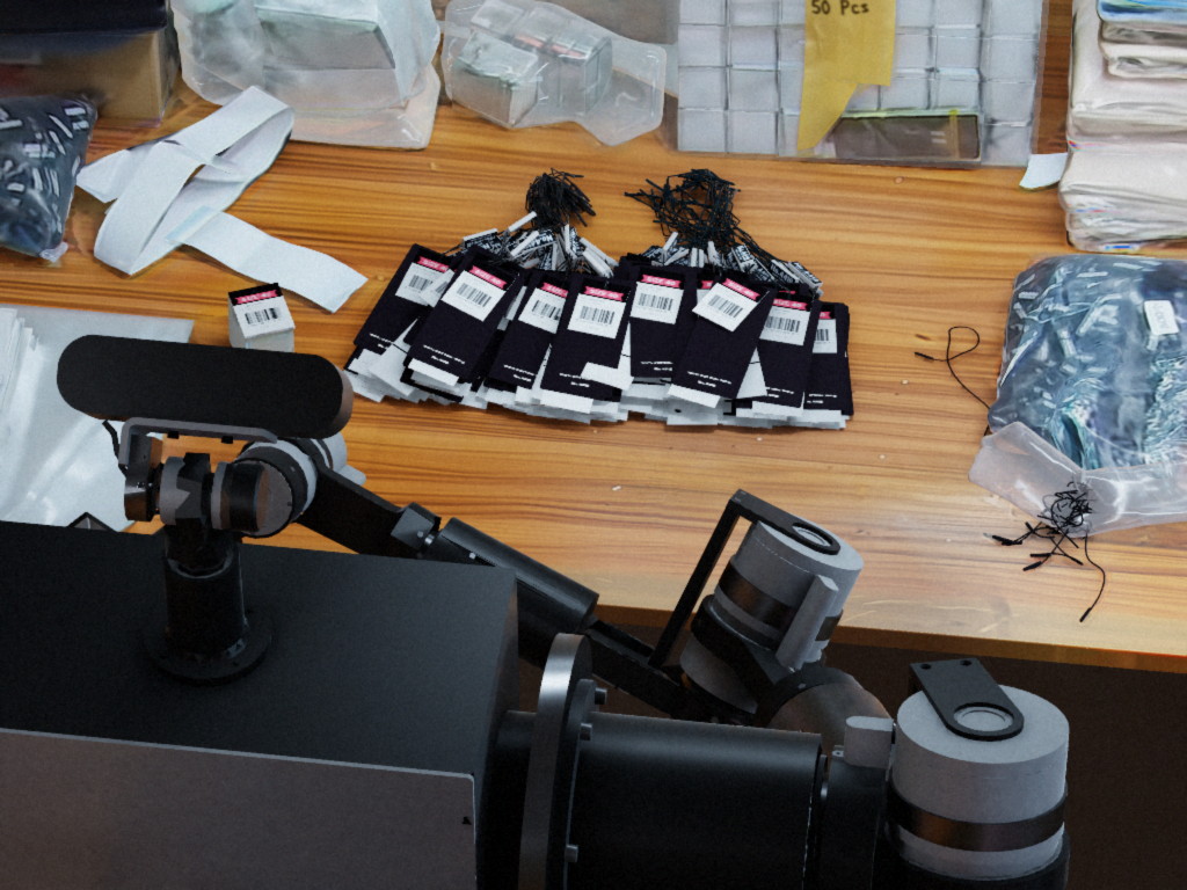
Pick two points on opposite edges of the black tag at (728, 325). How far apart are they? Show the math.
True size: about 4.9 cm
Endpoints: (697, 318), (761, 334)
Apparent size = sqrt((761 - 697)^2 + (334 - 318)^2) = 66 px
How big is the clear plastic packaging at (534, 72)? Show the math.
True size: about 17.9 cm
Endpoints: (440, 56), (664, 95)
Apparent size = sqrt((664 - 440)^2 + (95 - 56)^2) = 227 px
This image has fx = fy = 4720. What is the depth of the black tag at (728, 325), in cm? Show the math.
Depth = focal length * true size / apparent size = 4720 * 4.9 / 66 = 350.4 cm
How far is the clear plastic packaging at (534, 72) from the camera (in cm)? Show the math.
Depth = focal length * true size / apparent size = 4720 * 17.9 / 227 = 372.2 cm
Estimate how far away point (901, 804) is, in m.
2.66
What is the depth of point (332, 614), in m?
2.68
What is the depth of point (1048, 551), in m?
3.38
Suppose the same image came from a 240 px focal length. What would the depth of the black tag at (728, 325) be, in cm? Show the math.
Depth = focal length * true size / apparent size = 240 * 4.9 / 66 = 17.8 cm
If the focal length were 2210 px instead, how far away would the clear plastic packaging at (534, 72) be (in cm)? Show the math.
Depth = focal length * true size / apparent size = 2210 * 17.9 / 227 = 174.3 cm
